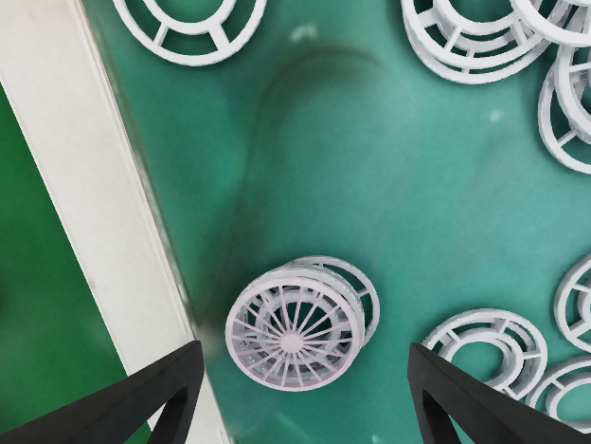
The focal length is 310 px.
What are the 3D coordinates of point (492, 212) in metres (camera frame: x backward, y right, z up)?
(-0.122, 0.078, 0.003)

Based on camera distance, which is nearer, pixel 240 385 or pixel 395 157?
pixel 395 157

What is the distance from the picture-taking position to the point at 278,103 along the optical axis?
11.5 centimetres

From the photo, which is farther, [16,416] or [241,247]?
[16,416]

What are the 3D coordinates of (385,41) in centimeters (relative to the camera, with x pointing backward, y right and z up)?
(-10.7, 3.1, 6.1)

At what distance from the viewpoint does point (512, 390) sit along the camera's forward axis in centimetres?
14.0

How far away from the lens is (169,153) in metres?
0.123

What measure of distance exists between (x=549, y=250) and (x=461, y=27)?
0.093 m

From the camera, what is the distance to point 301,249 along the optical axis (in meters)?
0.132

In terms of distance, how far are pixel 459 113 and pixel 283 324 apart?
0.109m

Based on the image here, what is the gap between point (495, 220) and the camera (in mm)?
123

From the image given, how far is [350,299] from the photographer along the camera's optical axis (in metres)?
0.117

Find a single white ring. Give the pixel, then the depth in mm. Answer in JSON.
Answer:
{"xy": [214, 57], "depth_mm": 108}

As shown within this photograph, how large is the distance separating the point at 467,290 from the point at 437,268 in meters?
0.017

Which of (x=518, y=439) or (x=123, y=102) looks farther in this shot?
(x=123, y=102)

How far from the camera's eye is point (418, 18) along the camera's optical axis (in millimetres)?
96

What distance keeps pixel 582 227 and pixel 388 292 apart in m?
0.079

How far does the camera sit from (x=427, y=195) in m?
0.122
